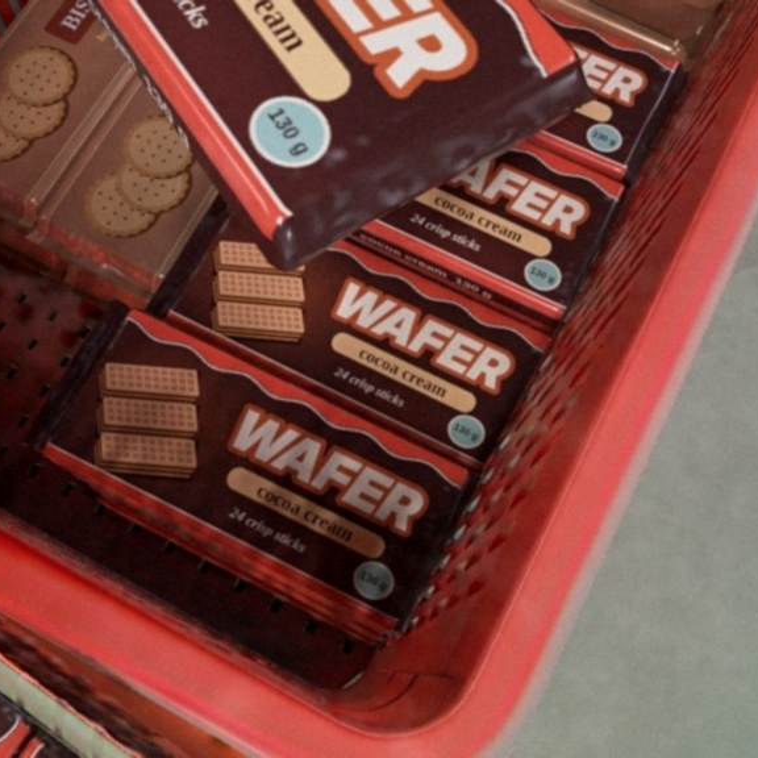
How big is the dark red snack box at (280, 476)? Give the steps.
Actual size ≈ 20.5 cm
Endpoints: (67, 369), (440, 556)
Size in pixels = sqrt((440 - 67)^2 + (556 - 369)^2) = 417 px
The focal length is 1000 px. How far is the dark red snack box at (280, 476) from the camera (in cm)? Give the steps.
Distance from the camera = focal length * actual size / size in pixels = 1000 * 20.5 / 417 = 49.2 cm
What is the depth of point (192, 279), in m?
0.530
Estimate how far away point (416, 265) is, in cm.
53.1
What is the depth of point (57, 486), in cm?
62.3
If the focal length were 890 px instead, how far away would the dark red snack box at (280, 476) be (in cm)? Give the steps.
Distance from the camera = focal length * actual size / size in pixels = 890 * 20.5 / 417 = 43.8 cm
